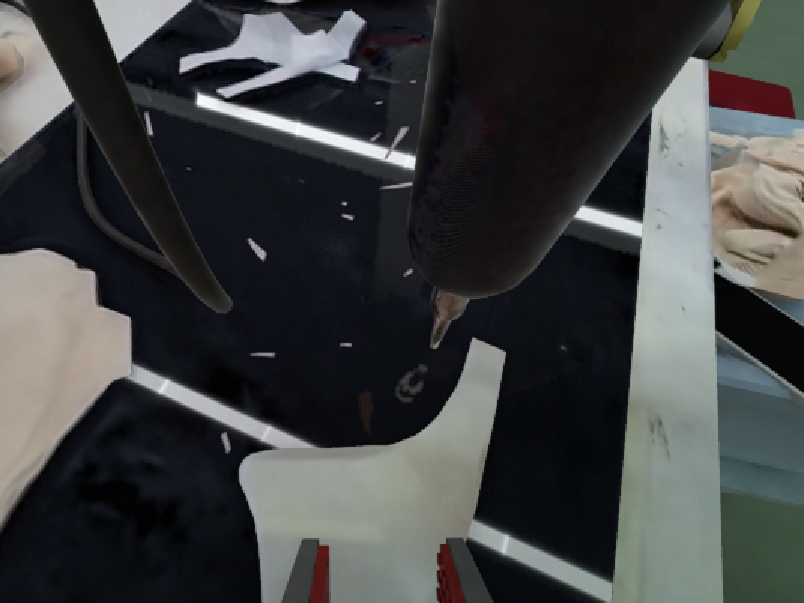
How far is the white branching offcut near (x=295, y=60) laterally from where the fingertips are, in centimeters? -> Left by 5.8 cm
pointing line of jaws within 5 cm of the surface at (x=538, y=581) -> No
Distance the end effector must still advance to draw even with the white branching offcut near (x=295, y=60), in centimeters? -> Approx. 22.2 cm
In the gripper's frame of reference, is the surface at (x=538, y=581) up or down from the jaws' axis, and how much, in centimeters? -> Down by 4.2 cm
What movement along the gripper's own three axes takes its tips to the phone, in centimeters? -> Right by 36.3 cm, up by 1.7 cm and forward by 24.2 cm
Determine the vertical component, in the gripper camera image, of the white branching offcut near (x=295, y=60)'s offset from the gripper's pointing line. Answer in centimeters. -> Up by 24.1 cm
